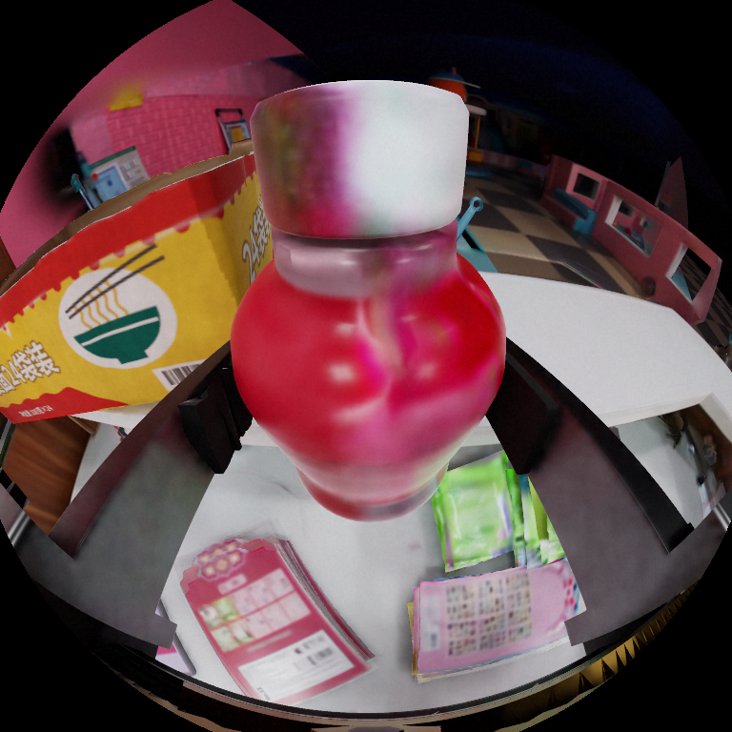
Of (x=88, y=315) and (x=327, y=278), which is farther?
(x=88, y=315)

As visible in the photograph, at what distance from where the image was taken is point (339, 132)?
2.3cm

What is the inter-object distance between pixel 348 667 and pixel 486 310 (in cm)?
31.8

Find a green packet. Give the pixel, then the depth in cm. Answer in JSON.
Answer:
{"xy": [468, 518], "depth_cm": 23.8}

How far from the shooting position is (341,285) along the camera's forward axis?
0.126ft

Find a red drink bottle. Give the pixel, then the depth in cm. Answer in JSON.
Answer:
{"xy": [332, 332], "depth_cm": 4.2}

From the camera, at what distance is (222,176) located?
10.2cm

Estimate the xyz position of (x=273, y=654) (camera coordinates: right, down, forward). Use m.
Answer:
(-0.092, 0.285, 0.150)

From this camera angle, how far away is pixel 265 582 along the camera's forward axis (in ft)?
0.66

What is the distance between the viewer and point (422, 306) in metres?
0.04

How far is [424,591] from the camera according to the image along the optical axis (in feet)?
0.64

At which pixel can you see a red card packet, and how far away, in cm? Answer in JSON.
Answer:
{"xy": [260, 651], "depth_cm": 15.0}

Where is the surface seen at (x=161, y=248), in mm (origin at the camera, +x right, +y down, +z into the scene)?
(-106, -61, 104)

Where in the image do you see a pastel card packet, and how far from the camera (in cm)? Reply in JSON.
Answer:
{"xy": [446, 610], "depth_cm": 17.9}

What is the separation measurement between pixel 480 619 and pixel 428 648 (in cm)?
5.9

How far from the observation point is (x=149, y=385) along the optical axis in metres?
0.17

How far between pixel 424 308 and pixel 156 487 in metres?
0.05

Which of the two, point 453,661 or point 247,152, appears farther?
point 247,152

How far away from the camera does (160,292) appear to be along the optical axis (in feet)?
0.40

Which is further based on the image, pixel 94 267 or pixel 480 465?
pixel 480 465

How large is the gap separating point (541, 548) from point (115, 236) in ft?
1.32
